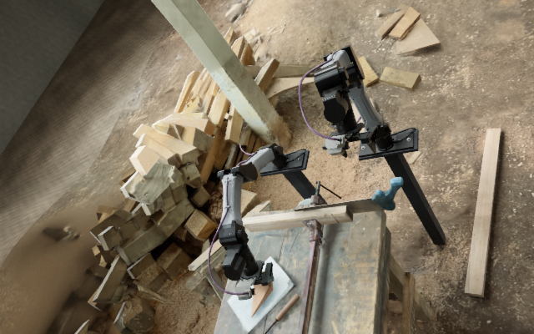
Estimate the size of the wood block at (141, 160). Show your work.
Actual span ≈ 11.1 cm
Edges: (135, 169), (151, 149)
Span in pixels = sqrt((151 - 135)^2 + (169 - 149)^2) = 26 px
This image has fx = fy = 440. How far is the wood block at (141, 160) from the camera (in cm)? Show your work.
Depth = focal length * actual span / span in pixels = 440 * 11.1 / 26 = 187.8 cm
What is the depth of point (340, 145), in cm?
114.8
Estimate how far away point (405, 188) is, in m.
1.840
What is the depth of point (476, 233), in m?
2.116
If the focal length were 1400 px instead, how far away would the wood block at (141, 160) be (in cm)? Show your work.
Depth = focal length * actual span / span in pixels = 1400 * 11.1 / 26 = 597.7 cm
